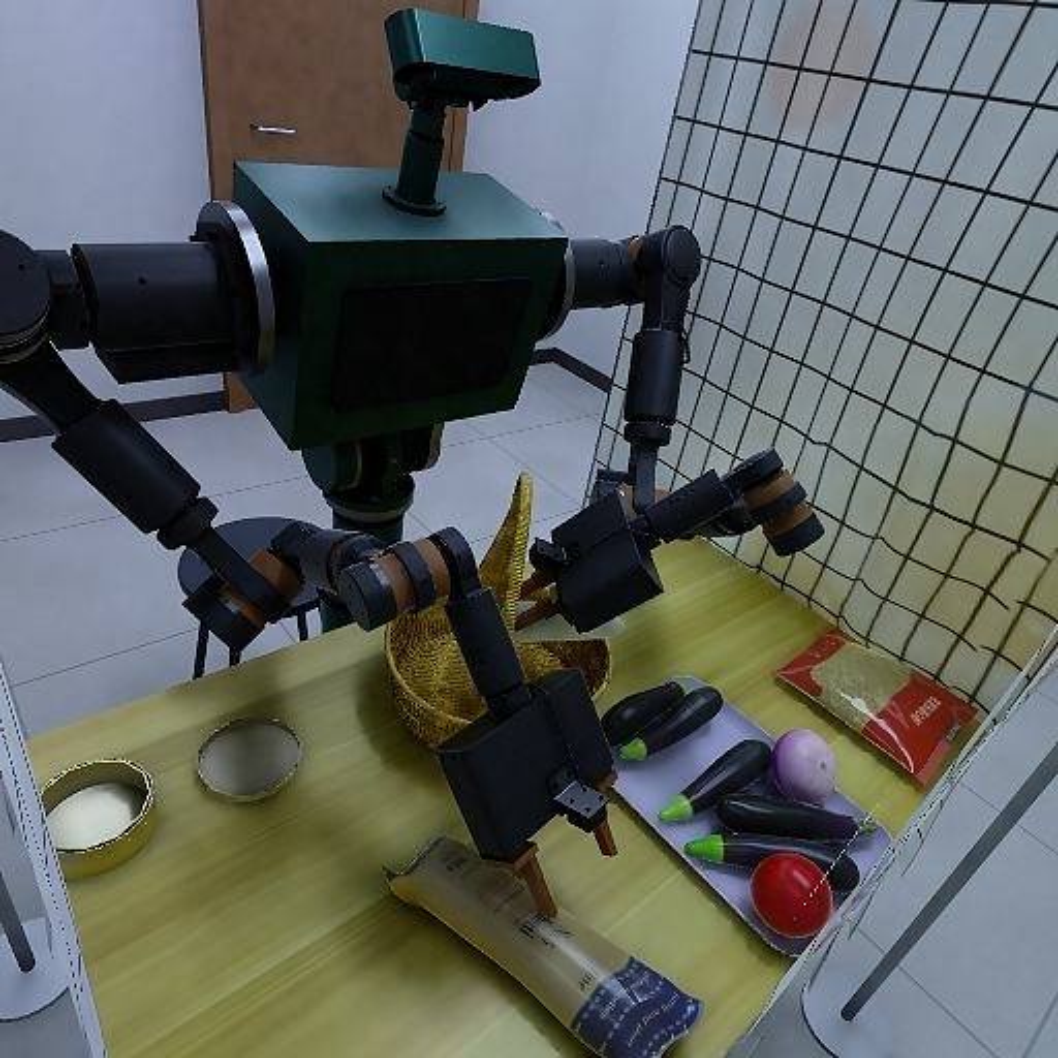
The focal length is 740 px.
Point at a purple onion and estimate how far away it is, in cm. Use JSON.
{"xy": [806, 775], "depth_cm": 78.0}
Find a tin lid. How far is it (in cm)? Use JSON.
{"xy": [236, 763], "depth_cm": 74.1}
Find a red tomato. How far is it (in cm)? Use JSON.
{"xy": [788, 883], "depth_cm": 65.1}
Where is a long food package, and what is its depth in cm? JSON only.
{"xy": [616, 1001], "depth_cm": 56.7}
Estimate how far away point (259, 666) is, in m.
0.857
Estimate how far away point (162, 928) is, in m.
0.604
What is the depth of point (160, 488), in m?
0.722
